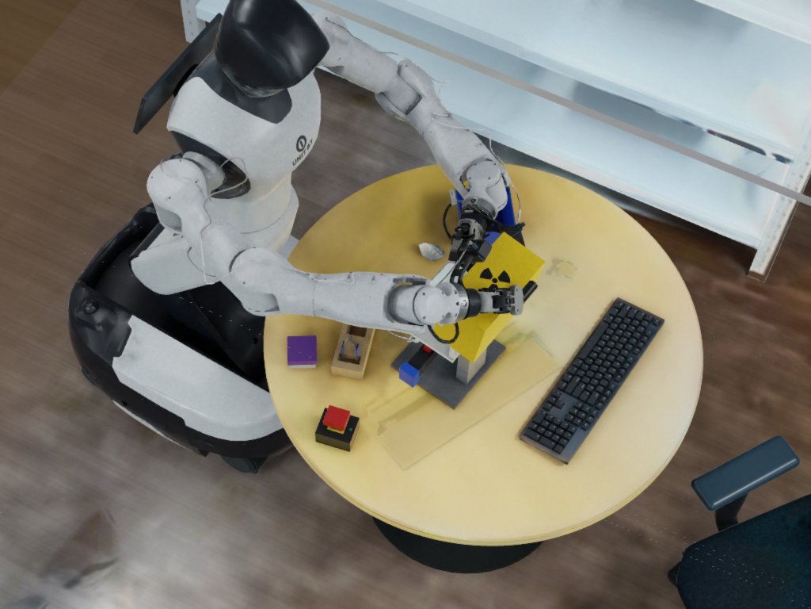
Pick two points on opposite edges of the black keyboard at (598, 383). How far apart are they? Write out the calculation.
True span ≈ 12.9 cm
Edges: (569, 364), (615, 395)
Span in pixels = √((615 − 569)² + (395 − 364)²) = 55 px
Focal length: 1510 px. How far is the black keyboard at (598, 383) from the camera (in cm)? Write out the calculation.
Depth = focal length × true span ÷ span in pixels = 1510 × 12.9 ÷ 55 = 354.2 cm
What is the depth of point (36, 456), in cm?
410.6
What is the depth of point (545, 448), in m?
3.306
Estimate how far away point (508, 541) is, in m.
3.211
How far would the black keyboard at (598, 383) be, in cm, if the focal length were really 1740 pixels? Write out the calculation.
Depth = focal length × true span ÷ span in pixels = 1740 × 12.9 ÷ 55 = 408.1 cm
